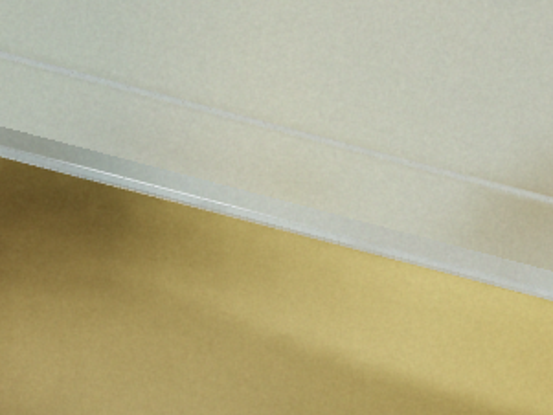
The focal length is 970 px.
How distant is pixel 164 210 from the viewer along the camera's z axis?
20.0 cm

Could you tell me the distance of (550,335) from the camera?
0.21 metres

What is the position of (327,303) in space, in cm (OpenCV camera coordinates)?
(1.1, 2.0, 20.4)

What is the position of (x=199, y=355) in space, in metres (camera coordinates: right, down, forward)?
(-0.016, 0.031, 0.203)

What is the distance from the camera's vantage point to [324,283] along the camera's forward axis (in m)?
0.20

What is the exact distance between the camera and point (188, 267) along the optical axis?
20.1cm

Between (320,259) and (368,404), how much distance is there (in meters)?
0.03

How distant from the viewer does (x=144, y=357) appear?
0.20m

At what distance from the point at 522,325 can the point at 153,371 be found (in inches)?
3.09

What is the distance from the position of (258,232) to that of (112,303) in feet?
0.11

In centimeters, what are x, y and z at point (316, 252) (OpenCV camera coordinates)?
(0.8, 0.9, 20.3)

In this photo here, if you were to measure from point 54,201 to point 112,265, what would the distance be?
0.059 ft

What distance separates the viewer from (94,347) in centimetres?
20.0

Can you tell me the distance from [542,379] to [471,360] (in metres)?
0.02

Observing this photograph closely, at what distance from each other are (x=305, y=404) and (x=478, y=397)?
1.45 inches

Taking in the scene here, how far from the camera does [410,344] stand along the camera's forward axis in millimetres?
207

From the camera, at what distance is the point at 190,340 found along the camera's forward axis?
0.20 m

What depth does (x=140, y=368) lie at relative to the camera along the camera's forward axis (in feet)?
0.66
